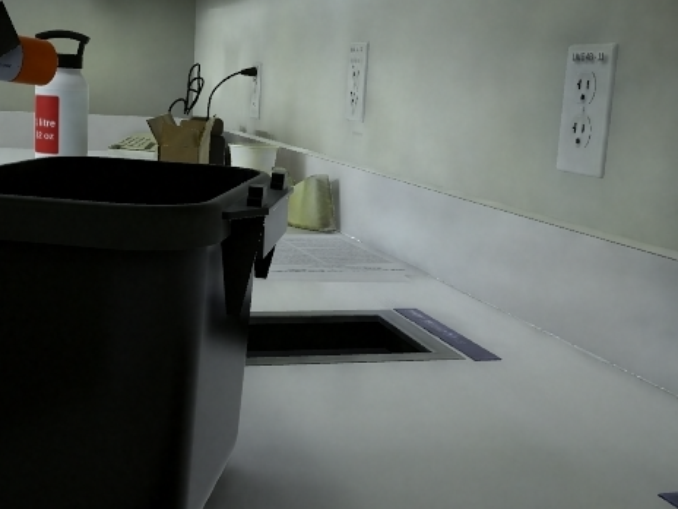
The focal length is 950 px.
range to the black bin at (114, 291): 0.3 m
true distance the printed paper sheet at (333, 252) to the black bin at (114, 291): 0.9 m
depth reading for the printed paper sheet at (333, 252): 1.2 m
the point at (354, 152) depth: 1.4 m
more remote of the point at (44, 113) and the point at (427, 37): The point at (44, 113)
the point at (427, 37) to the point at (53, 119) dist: 0.7 m
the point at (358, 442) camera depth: 0.6 m
